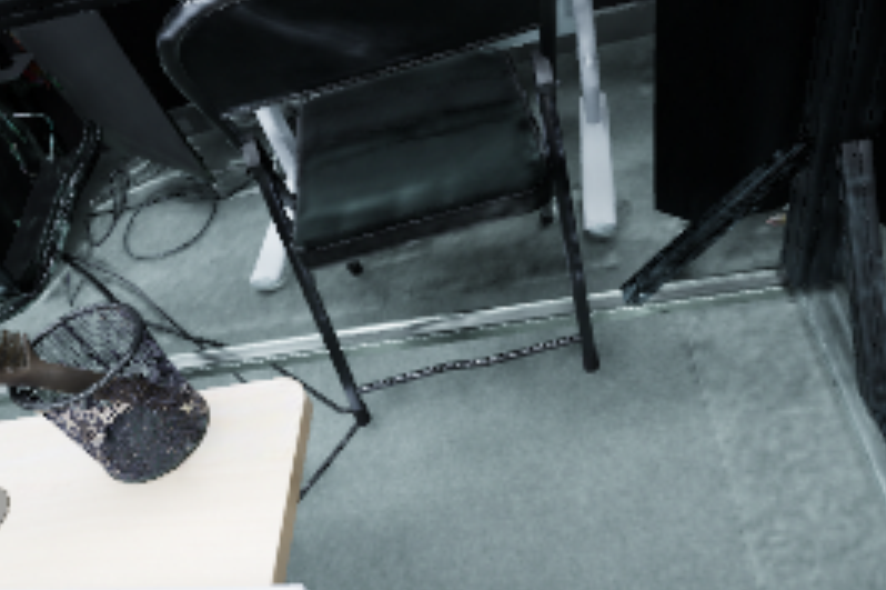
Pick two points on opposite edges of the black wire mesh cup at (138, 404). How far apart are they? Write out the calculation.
Actual size: about 12.9 cm
Endpoints: (42, 330), (196, 449)
Apparent size = sqrt((196 - 42)^2 + (449 - 330)^2) = 195 px
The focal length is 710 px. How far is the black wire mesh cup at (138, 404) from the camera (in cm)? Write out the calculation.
Depth = focal length * actual size / apparent size = 710 * 12.9 / 195 = 47.0 cm
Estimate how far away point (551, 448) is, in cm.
115.9
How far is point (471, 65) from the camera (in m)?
1.171
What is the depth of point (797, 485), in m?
1.026
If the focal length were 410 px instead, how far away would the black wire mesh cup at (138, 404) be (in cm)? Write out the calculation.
Depth = focal length * actual size / apparent size = 410 * 12.9 / 195 = 27.1 cm
